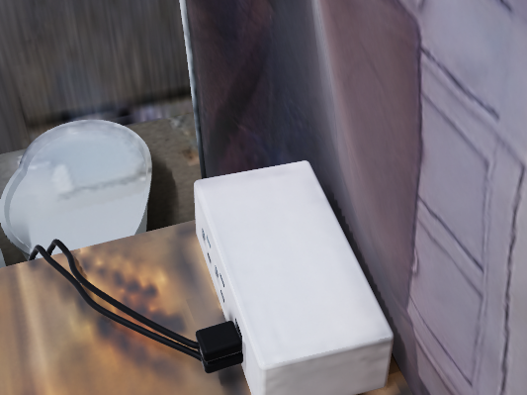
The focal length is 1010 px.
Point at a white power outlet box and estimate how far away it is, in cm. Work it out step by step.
Location: (300, 245)
Opposite edges: (221, 307), (357, 260)
Size in pixels = sqrt((357 - 221)^2 + (307 - 260)^2) = 144 px
Physical size ≈ 7.9 cm
Distance from the camera = focal length * physical size / size in pixels = 1010 * 7.9 / 144 = 55.4 cm
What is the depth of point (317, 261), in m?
0.54
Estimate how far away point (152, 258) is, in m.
0.60
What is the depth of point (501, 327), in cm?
39.1
